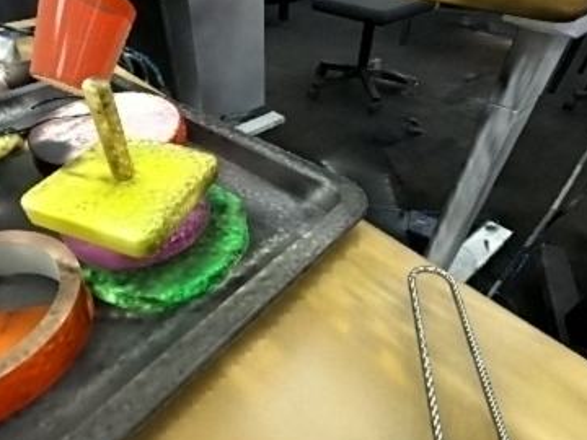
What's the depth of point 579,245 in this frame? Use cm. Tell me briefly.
129 cm, roughly.

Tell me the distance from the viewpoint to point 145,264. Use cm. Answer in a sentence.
It's 16 cm away.

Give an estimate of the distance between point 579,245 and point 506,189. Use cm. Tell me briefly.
About 31 cm apart.

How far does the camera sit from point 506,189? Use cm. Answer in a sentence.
It's roughly 150 cm from the lens.

